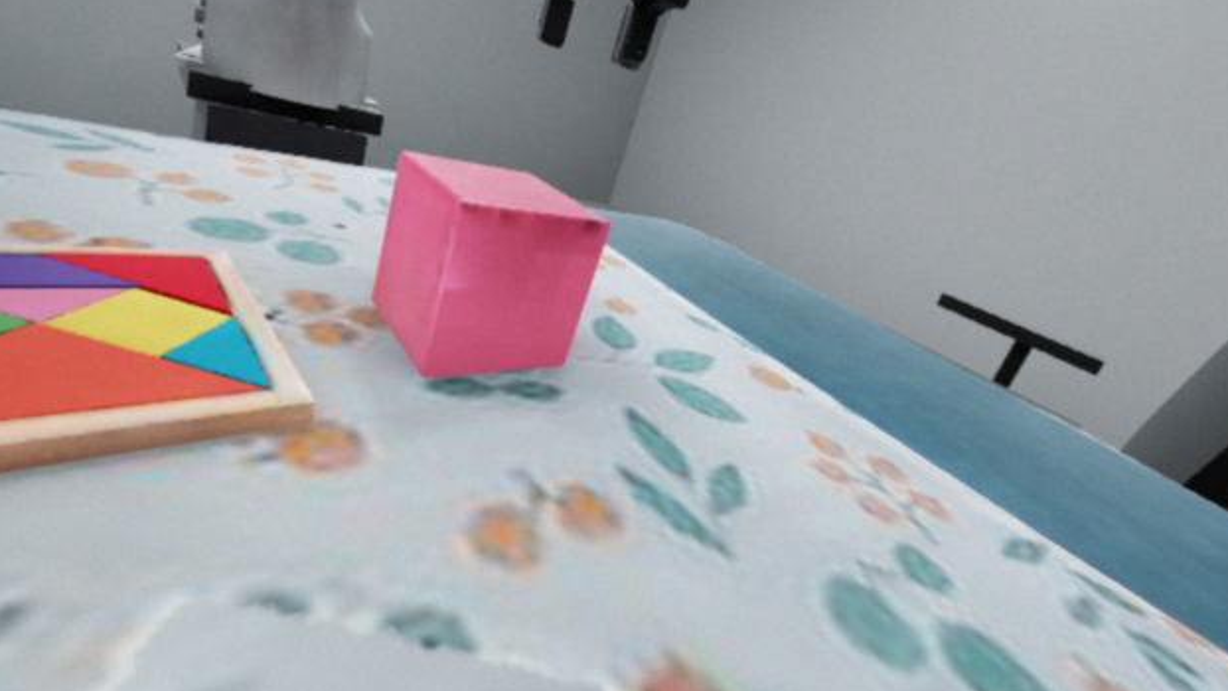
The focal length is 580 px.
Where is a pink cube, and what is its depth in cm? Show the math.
Position in the image: (524, 299)
Edges: (379, 255), (586, 298)
Span in the image = √((586 − 379)² + (298 − 255)²) = 211 px
Physical span ≈ 9.2 cm
Distance from the camera = focal length × physical span ÷ span in the image = 580 × 9.2 ÷ 211 = 25.3 cm
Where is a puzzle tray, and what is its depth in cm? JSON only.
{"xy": [18, 439], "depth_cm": 13.3}
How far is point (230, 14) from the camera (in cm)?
54.3
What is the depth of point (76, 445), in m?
0.140
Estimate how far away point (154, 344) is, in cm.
17.8
